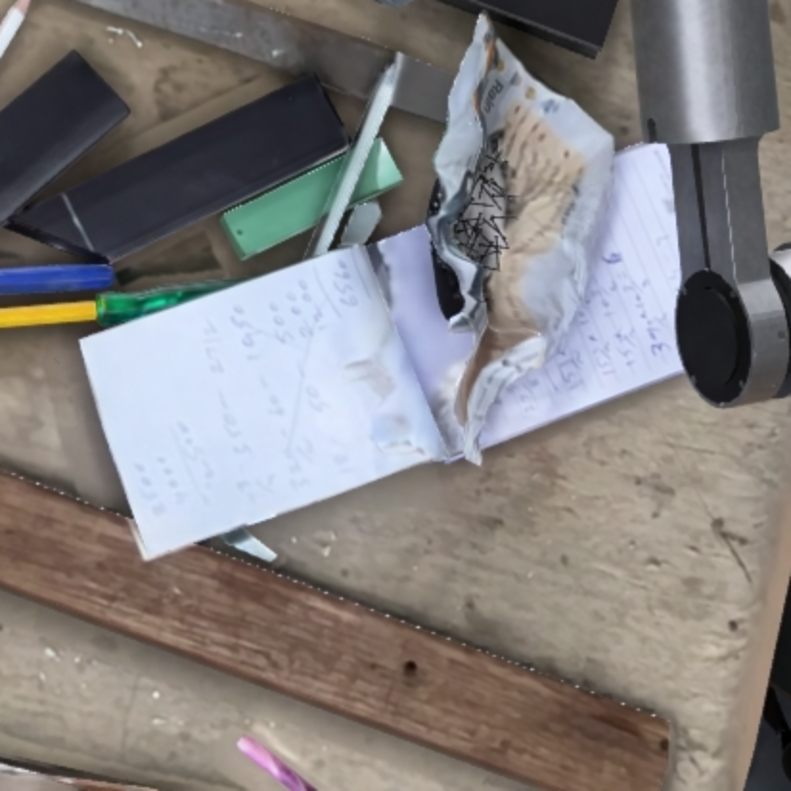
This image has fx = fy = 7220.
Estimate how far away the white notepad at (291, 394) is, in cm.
331.8
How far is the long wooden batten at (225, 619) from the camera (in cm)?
328.2
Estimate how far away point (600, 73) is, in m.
3.39
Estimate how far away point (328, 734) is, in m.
3.25
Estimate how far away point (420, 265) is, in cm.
332.2
